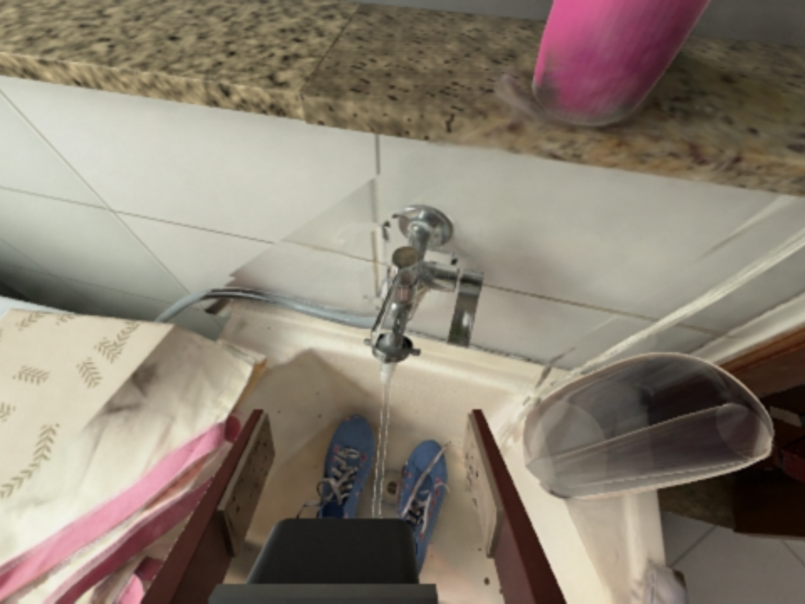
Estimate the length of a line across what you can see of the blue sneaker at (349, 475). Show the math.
True size ≈ 7.8 cm
Opposite edges: (323, 464), (365, 482)
Size in pixels = √((365 - 323)² + (482 - 464)²) = 46 px
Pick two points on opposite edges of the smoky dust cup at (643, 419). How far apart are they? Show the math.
True size ≈ 10.2 cm
Opposite edges: (631, 357), (657, 488)
Size in pixels = √((657 - 631)² + (488 - 357)²) = 134 px
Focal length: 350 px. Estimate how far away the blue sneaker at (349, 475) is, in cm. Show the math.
Depth = focal length · true size / size in pixels = 350 · 7.8 / 46 = 59.3 cm
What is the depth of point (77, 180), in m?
0.39
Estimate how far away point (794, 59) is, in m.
0.23
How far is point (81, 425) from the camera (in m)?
0.44
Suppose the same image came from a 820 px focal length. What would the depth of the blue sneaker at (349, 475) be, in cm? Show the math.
Depth = focal length · true size / size in pixels = 820 · 7.8 / 46 = 139.0 cm
